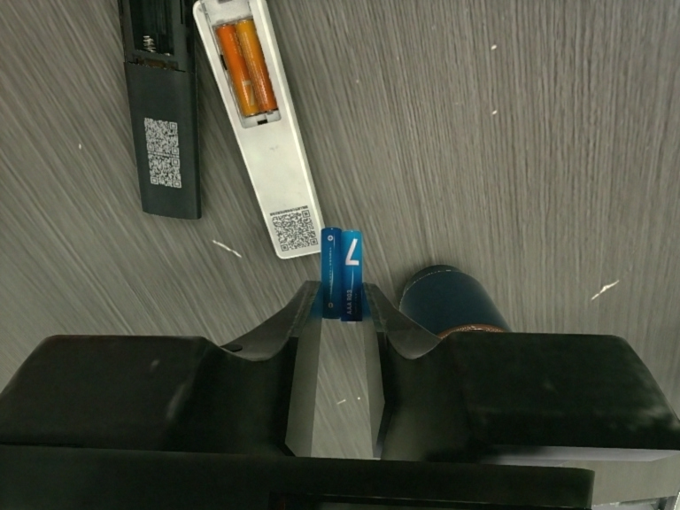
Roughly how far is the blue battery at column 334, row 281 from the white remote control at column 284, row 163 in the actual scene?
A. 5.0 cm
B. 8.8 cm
B.
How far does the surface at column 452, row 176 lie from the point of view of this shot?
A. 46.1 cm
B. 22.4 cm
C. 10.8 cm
B.
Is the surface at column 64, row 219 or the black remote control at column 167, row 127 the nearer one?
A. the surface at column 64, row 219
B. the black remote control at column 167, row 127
B.
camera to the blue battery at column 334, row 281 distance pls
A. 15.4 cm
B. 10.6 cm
A.
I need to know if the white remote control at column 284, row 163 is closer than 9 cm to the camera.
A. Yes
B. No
B.
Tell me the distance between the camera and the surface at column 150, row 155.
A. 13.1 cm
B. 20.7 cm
B.
